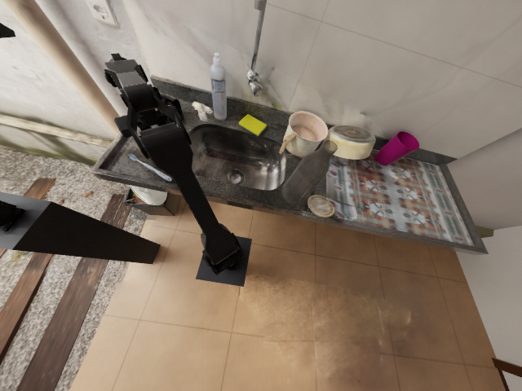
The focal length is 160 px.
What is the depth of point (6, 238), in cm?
42.4
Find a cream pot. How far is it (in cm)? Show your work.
Location: (303, 128)
Edges: (299, 156), (312, 113)
Size in pixels = sqrt((312 - 299)^2 + (156 - 113)^2) = 45 px
True size: about 19.2 cm
Depth = focal length * true size / size in pixels = 160 * 19.2 / 45 = 68.3 cm
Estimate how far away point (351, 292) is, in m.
1.302
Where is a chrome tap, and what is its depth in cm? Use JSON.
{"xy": [256, 77], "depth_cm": 61.7}
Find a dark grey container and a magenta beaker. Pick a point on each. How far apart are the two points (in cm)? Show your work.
Dark grey container: pixel (317, 160), depth: about 41.7 cm
Magenta beaker: pixel (390, 154), depth: about 73.0 cm
Offset in the image plane: about 45.0 cm
Depth offset = 73.0 - 41.7 = 31.3 cm
Total distance = sqrt(offset in the image plane^2 + depth offset^2) = sqrt(45.0^2 + 31.3^2) = 54.8 cm
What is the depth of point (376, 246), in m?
1.512
